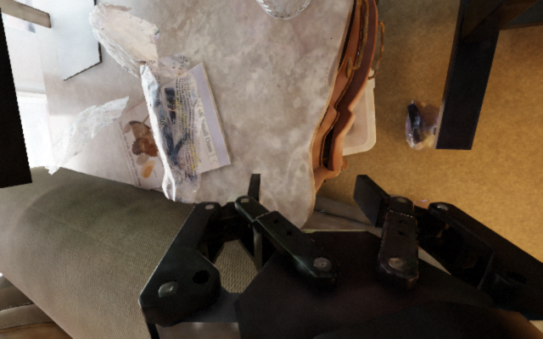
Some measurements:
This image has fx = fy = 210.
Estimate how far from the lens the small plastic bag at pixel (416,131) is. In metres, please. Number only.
0.619
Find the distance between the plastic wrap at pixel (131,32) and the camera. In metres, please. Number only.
0.273
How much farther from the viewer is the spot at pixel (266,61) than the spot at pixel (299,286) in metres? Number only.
0.193
